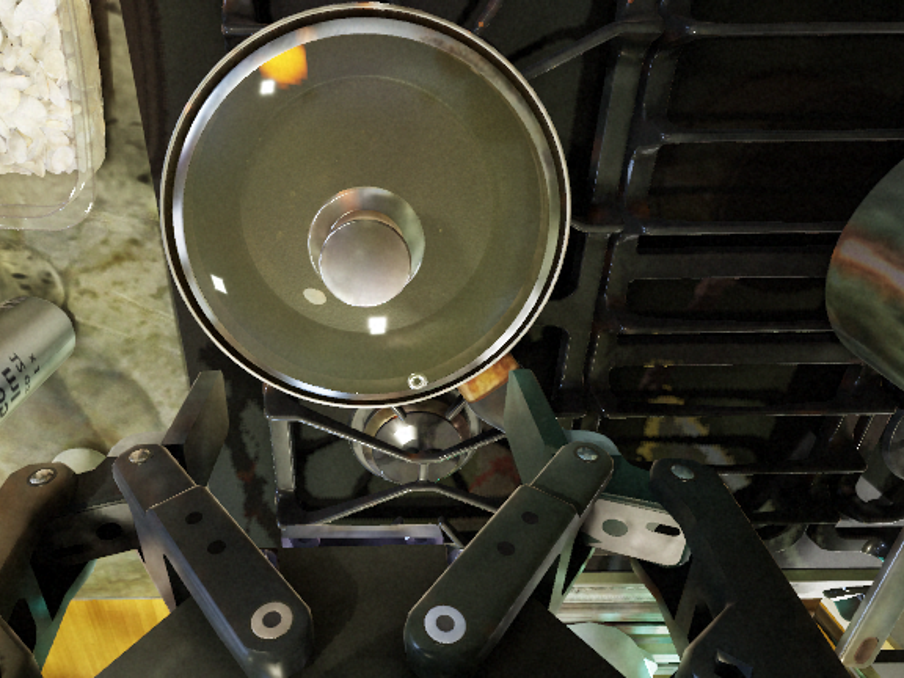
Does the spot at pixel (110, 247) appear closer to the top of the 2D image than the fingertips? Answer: Yes.
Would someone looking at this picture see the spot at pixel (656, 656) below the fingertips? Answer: Yes.
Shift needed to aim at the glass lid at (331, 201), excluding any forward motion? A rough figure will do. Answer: Adjust 2 cm to the left and 3 cm up.
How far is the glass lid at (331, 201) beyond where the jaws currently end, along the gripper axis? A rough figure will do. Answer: Looks like 10 cm.
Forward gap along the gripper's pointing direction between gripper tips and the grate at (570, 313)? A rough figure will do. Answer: Roughly 18 cm.
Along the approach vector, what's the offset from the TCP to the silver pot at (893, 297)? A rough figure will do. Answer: It's 10 cm.
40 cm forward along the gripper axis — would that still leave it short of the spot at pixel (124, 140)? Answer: No
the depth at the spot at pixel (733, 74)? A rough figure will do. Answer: Looks like 33 cm.
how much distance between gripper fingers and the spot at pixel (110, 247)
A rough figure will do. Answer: 28 cm from the fingertips.
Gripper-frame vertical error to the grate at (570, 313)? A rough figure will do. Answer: The up/down move of the end effector in its own frame that lines it up with the grate at (570, 313) is 6 cm down.
